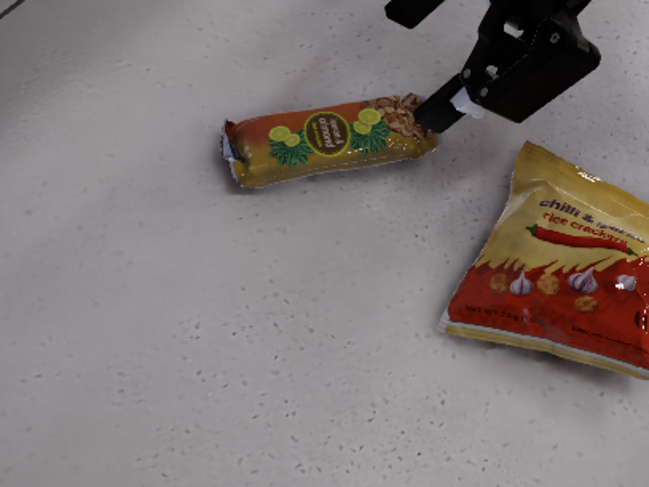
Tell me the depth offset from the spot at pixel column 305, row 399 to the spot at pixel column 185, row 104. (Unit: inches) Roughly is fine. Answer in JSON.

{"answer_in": 4}

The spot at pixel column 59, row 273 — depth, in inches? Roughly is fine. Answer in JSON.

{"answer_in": 28}

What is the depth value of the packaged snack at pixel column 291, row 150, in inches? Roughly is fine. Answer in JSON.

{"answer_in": 28}

